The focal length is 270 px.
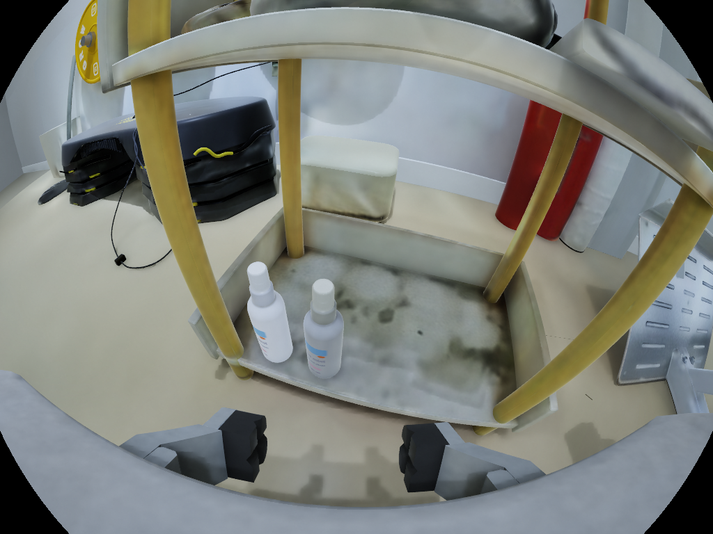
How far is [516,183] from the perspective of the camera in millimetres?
613

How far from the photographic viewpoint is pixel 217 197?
0.548 metres

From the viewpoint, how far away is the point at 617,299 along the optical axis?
122 mm

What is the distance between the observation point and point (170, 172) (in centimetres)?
13.6

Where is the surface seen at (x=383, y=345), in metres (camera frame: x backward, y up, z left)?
(-0.323, -0.097, -0.033)

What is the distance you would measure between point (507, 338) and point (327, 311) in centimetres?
27.9

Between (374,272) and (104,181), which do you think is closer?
(374,272)

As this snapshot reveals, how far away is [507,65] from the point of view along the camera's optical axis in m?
0.061

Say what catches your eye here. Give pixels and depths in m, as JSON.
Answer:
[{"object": "yellow legged shelf rack", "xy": [450, 342], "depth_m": 0.332}, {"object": "black aerobic step platform", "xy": [99, 169], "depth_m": 0.626}, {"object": "small white spray bottle", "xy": [270, 316], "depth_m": 0.234}]

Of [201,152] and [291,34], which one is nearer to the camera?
[291,34]

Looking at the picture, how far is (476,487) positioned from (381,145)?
744 mm

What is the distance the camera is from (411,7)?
0.201 feet

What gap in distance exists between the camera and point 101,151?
0.600m

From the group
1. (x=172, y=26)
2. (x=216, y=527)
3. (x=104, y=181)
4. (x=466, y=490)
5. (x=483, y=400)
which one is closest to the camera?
(x=216, y=527)

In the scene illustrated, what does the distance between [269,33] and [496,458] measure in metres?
0.152

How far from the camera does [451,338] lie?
336 mm

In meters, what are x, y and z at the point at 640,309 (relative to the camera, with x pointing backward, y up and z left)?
(-0.104, -0.028, -0.185)

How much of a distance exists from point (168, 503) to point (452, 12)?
0.460ft
